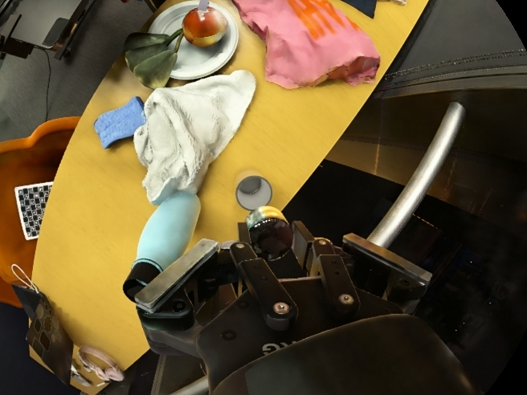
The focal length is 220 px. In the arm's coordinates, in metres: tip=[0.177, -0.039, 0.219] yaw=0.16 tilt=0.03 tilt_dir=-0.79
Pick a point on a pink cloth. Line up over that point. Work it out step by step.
Pink cloth: pixel (331, 44)
Spot straight below the gripper: (243, 174)
Error right in the picture: about 0.149 m
Error up in the picture: about 0.247 m
Picture right, in the arm's axes = (cos(yaw), sin(yaw)) = (cos(0.16), sin(0.16)) = (0.987, 0.159)
Picture up, in the arm's axes = (-sin(yaw), cos(yaw)) = (-0.159, 0.987)
Move = error right * picture right + error up * picture up = 0.149 * (0.987, 0.159) + 0.247 * (-0.159, 0.987) = (0.108, 0.267) m
Target = tip + move = (0.177, -0.039) + (0.108, 0.267) = (0.285, 0.228) m
Distance to move = sqrt(0.108^2 + 0.267^2) = 0.288 m
Lined up before the move (within 0.02 m)? 0.288 >= 0.02, so no
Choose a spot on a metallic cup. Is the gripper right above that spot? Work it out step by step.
Metallic cup: pixel (258, 192)
Spot straight below the gripper: (243, 174)
Error right in the picture: about 0.027 m
Error up in the picture: about -0.032 m
Picture right, in the arm's axes = (cos(yaw), sin(yaw)) = (cos(0.16), sin(0.16)) = (0.987, 0.159)
Picture up, in the arm's axes = (-sin(yaw), cos(yaw)) = (-0.159, 0.987)
Move = error right * picture right + error up * picture up = 0.027 * (0.987, 0.159) + (-0.032) * (-0.159, 0.987) = (0.032, -0.027) m
Target = tip + move = (0.177, -0.039) + (0.032, -0.027) = (0.209, -0.066) m
Distance to move = sqrt(0.032^2 + (-0.027)^2) = 0.042 m
Lined up (within 0.02 m)? 0.042 >= 0.02, so no
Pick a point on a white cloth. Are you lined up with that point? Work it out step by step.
White cloth: pixel (194, 134)
Spot straight below the gripper: (243, 174)
Error right in the picture: about -0.083 m
Error up in the picture: about 0.075 m
Picture right, in the arm's axes = (cos(yaw), sin(yaw)) = (cos(0.16), sin(0.16)) = (0.987, 0.159)
Picture up, in the arm's axes = (-sin(yaw), cos(yaw)) = (-0.159, 0.987)
Move = error right * picture right + error up * picture up = -0.083 * (0.987, 0.159) + 0.075 * (-0.159, 0.987) = (-0.094, 0.061) m
Target = tip + move = (0.177, -0.039) + (-0.094, 0.061) = (0.083, 0.022) m
Distance to move = sqrt((-0.094)^2 + 0.061^2) = 0.112 m
Lined up (within 0.02 m)? 0.112 >= 0.02, so no
